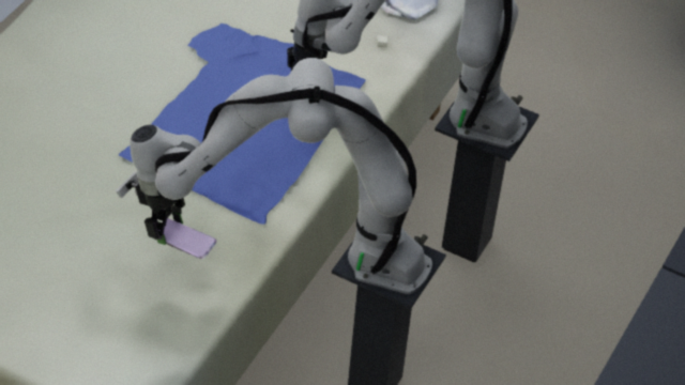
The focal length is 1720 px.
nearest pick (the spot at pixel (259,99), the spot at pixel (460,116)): the spot at pixel (259,99)
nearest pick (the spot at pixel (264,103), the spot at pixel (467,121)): the spot at pixel (264,103)
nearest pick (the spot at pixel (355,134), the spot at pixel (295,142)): the spot at pixel (355,134)
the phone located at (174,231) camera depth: 4.50 metres
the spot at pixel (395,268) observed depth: 4.48 metres
